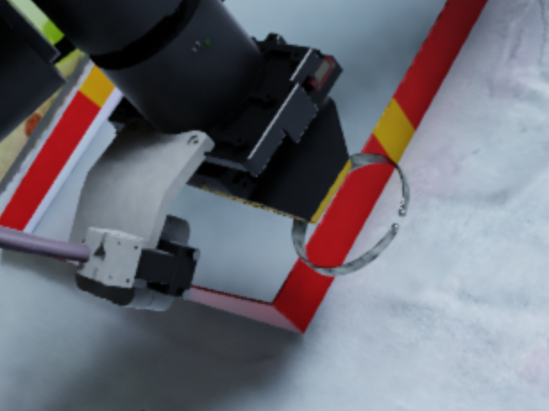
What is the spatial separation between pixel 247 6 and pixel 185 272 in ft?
1.280

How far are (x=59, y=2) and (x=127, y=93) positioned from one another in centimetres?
5.6

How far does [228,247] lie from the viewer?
28.76 inches

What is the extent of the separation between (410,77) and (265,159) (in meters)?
0.218

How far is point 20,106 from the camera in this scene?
469mm

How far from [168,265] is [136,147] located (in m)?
0.057

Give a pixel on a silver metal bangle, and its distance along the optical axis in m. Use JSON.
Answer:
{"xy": [301, 233], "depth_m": 0.588}

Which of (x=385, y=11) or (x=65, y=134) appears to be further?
(x=65, y=134)

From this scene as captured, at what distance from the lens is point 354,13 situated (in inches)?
31.23

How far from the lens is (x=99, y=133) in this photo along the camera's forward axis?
2.853 feet

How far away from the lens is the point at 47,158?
848 mm

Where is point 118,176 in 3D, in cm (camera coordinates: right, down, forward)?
(-6.6, -1.2, 52.1)

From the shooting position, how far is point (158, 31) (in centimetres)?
49.0

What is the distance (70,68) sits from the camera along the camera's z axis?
0.919m

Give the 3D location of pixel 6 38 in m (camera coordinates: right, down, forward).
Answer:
(-0.098, -0.061, 0.453)

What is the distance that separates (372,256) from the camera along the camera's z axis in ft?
1.798

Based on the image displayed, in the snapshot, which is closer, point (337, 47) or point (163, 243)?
point (163, 243)
